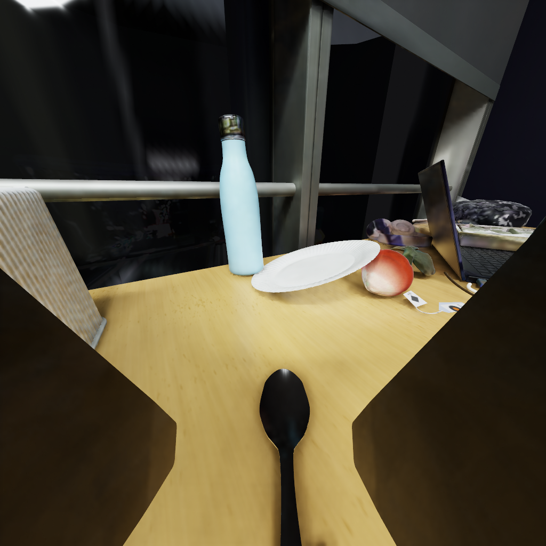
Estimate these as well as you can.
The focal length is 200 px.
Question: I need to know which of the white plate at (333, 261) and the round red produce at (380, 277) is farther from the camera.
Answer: The white plate.

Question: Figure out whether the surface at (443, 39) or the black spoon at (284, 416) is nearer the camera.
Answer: The black spoon at (284, 416).

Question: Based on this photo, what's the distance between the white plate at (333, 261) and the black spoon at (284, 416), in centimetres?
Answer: 27.1 cm.

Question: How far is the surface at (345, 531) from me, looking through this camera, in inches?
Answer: 4.0 in.

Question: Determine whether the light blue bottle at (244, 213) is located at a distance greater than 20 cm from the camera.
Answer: Yep.

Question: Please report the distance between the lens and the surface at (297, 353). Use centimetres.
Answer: 21.1 cm.

